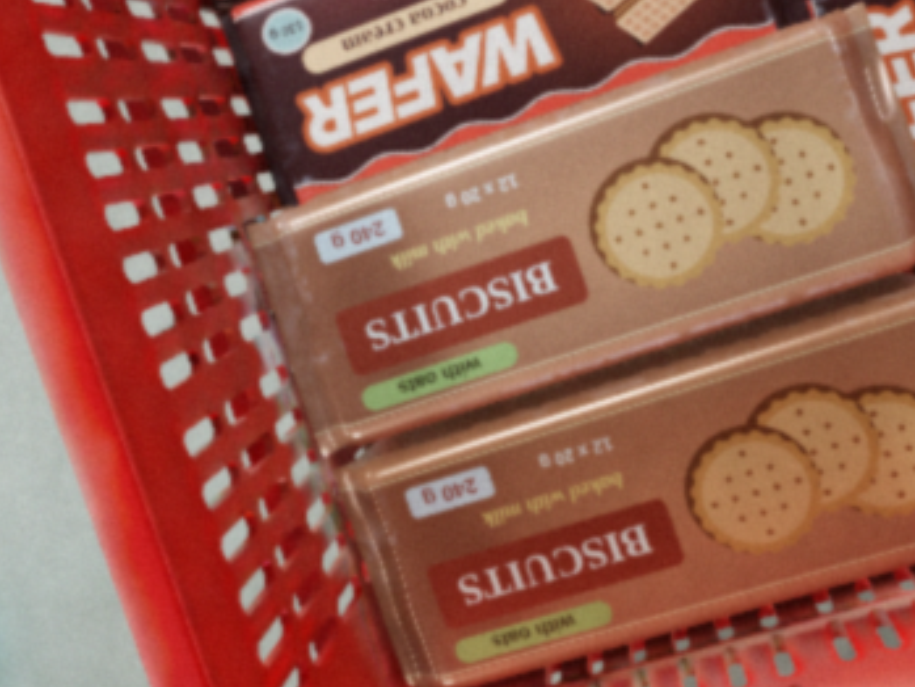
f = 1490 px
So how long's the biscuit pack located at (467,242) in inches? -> 8.4
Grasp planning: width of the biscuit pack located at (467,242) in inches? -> 3.3
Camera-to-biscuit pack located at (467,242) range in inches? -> 19.5
